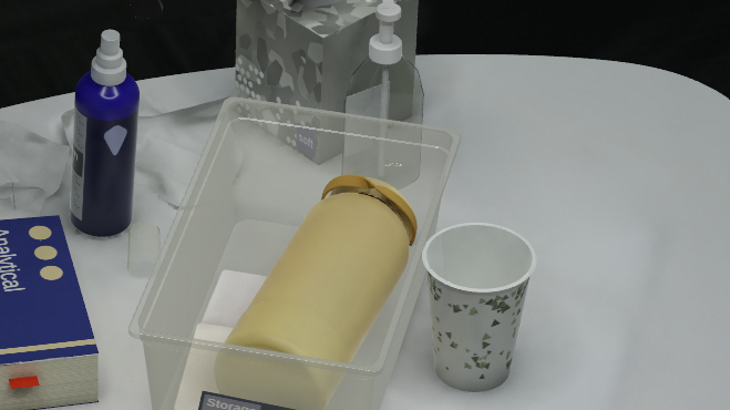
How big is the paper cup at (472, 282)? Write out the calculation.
True span ≈ 13.0 cm
Endpoints: (448, 385), (487, 223)
Span in pixels = √((487 − 448)² + (385 − 223)²) = 167 px
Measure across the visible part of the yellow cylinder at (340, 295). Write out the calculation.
True span ≈ 8.9 cm
Endpoints: (280, 257), (376, 318)
Span in pixels = √((376 − 280)² + (318 − 257)²) = 114 px
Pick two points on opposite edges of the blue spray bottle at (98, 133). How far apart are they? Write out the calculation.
True span ≈ 5.1 cm
Endpoints: (73, 132), (137, 135)
Span in pixels = √((137 − 73)² + (135 − 132)²) = 64 px
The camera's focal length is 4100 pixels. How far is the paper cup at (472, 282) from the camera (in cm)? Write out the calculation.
Distance = focal length × true span / span in pixels = 4100 × 13.0 / 167 = 319.2 cm
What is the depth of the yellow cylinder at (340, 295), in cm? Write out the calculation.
Distance = focal length × true span / span in pixels = 4100 × 8.9 / 114 = 320.1 cm
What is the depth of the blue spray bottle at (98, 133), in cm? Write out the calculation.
Distance = focal length × true span / span in pixels = 4100 × 5.1 / 64 = 326.7 cm
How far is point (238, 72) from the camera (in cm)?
346.5
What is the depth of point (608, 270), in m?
3.321
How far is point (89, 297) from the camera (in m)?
3.289
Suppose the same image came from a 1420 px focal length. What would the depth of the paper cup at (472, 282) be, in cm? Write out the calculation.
Distance = focal length × true span / span in pixels = 1420 × 13.0 / 167 = 110.5 cm
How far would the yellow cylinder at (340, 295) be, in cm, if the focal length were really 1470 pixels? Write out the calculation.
Distance = focal length × true span / span in pixels = 1470 × 8.9 / 114 = 114.8 cm
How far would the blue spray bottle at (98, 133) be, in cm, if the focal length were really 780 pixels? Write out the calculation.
Distance = focal length × true span / span in pixels = 780 × 5.1 / 64 = 62.2 cm
